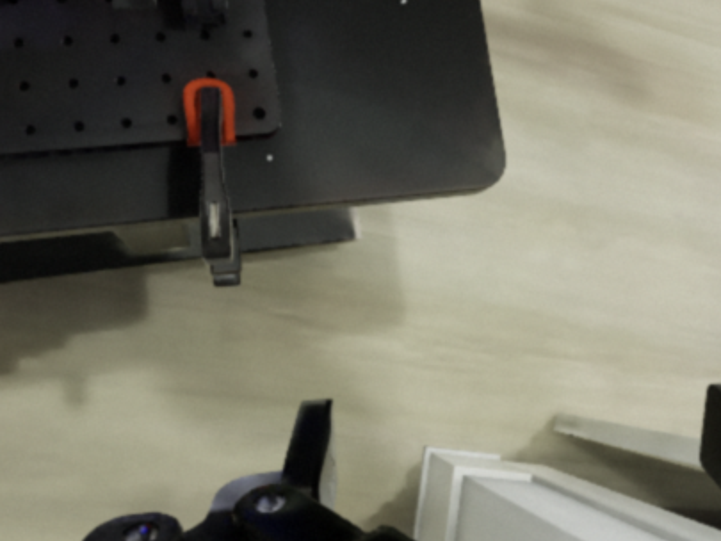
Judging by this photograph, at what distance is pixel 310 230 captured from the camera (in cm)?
108.1

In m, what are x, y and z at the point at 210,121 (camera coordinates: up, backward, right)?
(0.084, -0.395, -0.084)

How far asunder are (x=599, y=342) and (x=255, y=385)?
64.7 centimetres

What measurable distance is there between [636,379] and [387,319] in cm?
51.2

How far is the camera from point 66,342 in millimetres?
1097

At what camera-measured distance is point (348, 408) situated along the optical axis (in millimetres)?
1161

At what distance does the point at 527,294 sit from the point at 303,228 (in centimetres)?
45.1

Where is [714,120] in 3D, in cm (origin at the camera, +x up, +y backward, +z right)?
(31.8, -136.6, 75.0)

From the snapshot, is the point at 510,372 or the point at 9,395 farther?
the point at 510,372

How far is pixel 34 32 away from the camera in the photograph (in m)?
0.408

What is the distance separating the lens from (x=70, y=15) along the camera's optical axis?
413 mm

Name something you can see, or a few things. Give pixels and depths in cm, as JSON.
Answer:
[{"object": "door", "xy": [641, 444], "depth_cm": 94.4}]

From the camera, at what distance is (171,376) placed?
1118 mm

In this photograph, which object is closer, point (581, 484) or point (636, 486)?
point (581, 484)

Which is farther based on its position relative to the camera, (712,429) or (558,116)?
(558,116)

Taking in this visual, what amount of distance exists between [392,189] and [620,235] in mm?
983

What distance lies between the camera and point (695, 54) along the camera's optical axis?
1.376 m

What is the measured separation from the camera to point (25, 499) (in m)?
1.061
